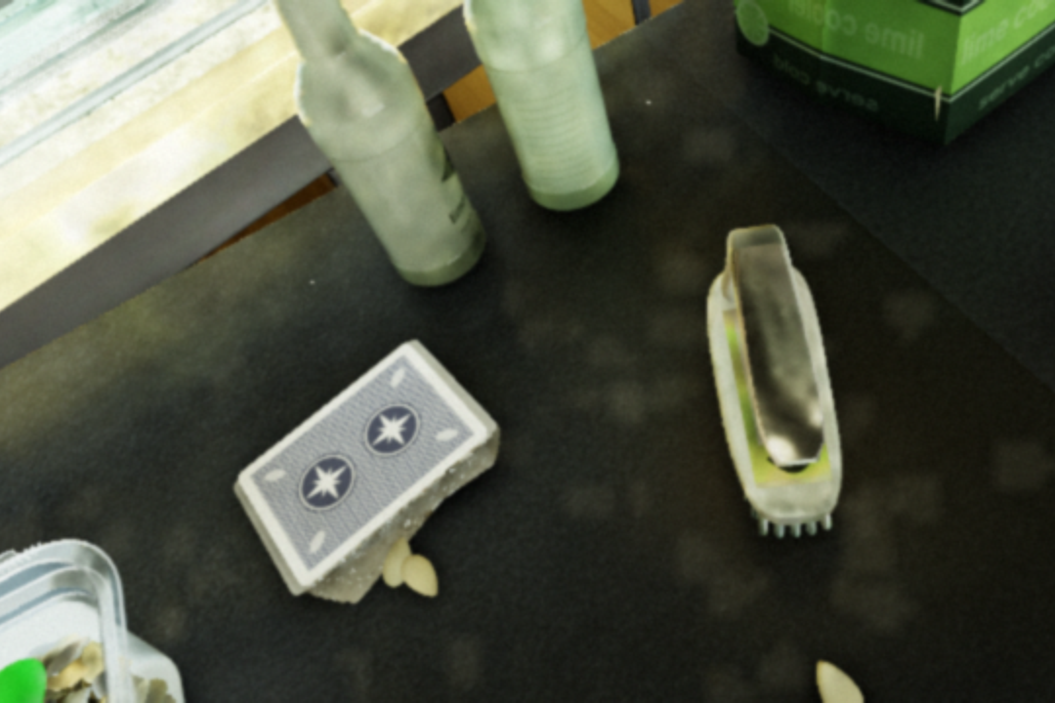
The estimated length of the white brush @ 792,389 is 0.10 m.
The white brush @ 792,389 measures 0.04 m across.
